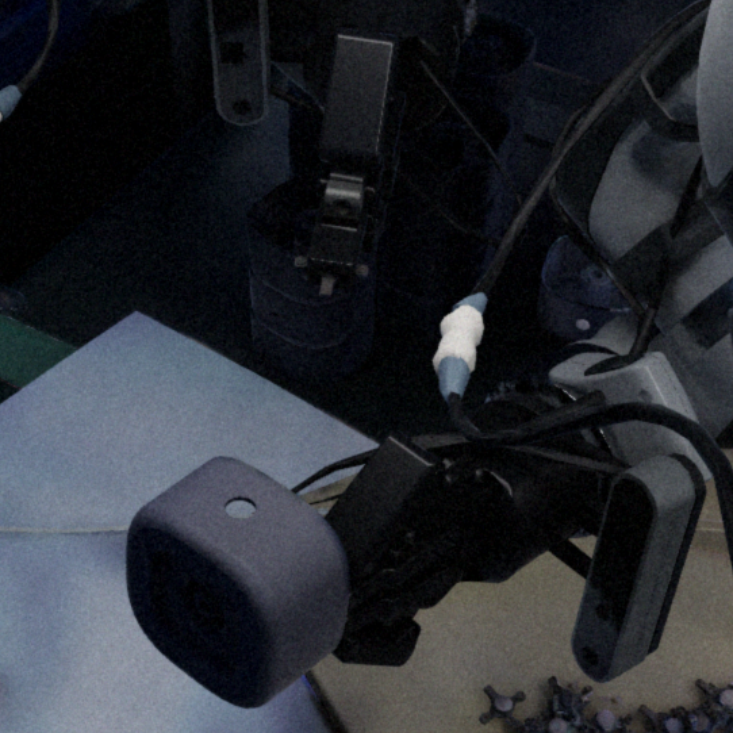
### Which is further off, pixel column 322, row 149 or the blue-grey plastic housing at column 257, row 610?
pixel column 322, row 149

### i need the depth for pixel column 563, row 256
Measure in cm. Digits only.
107.6

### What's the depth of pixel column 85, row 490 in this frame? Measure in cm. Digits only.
92.0

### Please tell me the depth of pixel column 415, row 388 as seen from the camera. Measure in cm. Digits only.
100.6

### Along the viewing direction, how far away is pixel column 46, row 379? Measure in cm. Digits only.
99.0

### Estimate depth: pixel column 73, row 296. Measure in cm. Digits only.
106.4

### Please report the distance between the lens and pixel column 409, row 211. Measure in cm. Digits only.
95.5

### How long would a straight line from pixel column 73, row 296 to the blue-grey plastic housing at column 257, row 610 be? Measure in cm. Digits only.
62.3

